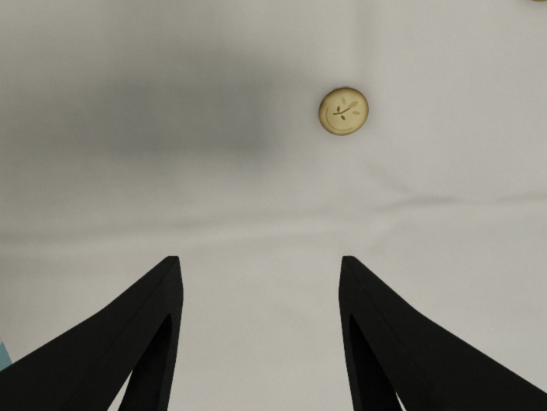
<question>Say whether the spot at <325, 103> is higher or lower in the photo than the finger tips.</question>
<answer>higher</answer>
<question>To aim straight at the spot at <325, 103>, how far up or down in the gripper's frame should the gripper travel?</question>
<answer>0.4 cm up</answer>
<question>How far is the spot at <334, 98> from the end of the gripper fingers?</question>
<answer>12.6 cm</answer>
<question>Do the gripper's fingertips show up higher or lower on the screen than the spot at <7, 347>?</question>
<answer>higher</answer>
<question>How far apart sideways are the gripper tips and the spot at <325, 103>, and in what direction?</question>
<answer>3.1 cm right</answer>
